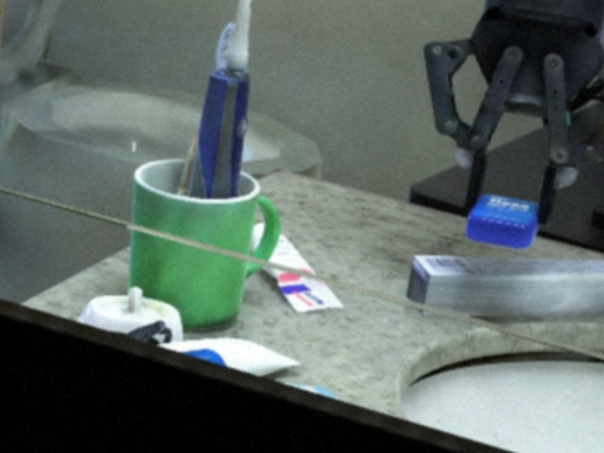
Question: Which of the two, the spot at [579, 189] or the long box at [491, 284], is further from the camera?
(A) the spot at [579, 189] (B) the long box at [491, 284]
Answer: A

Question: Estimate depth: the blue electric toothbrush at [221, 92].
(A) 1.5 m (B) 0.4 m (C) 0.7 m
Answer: A

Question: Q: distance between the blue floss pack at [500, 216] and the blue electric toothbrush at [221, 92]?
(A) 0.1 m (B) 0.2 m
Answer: B

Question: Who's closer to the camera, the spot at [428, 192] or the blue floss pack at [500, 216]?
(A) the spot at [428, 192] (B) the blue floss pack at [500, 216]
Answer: B

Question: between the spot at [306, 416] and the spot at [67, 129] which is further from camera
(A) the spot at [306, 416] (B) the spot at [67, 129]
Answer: B

